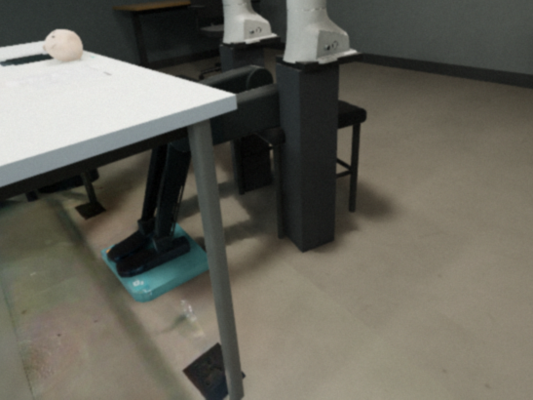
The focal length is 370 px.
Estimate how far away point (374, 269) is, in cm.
126.0
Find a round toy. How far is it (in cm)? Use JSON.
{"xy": [65, 45], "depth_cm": 98.0}
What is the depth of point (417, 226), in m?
1.445
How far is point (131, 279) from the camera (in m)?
1.255
